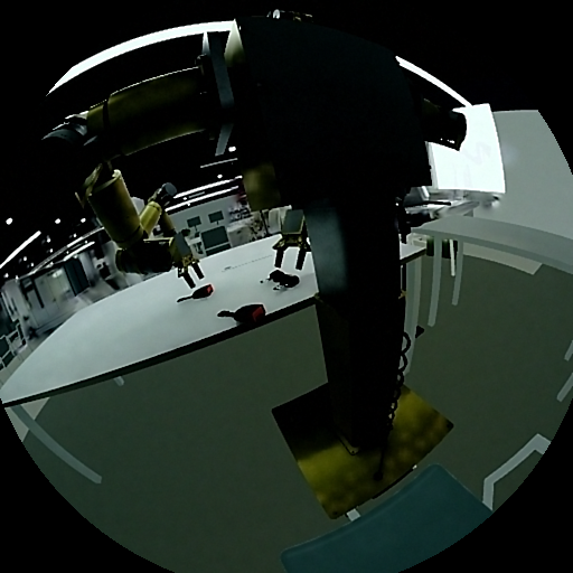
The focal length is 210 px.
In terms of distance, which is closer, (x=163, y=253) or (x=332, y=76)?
(x=332, y=76)

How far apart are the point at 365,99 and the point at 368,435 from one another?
0.809 meters

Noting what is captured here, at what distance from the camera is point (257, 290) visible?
2.298ft

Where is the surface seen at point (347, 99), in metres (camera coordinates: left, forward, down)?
(-0.079, 0.191, -0.244)

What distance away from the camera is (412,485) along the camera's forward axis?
0.254 m

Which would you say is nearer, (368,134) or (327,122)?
(327,122)

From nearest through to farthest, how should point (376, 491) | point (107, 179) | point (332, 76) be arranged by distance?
1. point (332, 76)
2. point (107, 179)
3. point (376, 491)

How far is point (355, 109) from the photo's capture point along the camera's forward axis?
0.199 metres

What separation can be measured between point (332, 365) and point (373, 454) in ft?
1.274

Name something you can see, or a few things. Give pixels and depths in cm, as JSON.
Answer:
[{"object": "black seat belt buckle", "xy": [252, 317], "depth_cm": 48.7}]

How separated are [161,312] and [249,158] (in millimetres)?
683

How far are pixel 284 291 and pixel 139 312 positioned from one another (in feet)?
2.175

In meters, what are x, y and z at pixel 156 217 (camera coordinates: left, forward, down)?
(0.397, 0.536, -0.209)

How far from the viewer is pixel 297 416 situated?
69.7 cm

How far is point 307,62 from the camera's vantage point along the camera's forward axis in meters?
0.156

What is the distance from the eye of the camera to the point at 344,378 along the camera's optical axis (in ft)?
1.372

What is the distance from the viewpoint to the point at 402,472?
1.267 ft

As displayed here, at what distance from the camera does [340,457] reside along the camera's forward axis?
0.506m
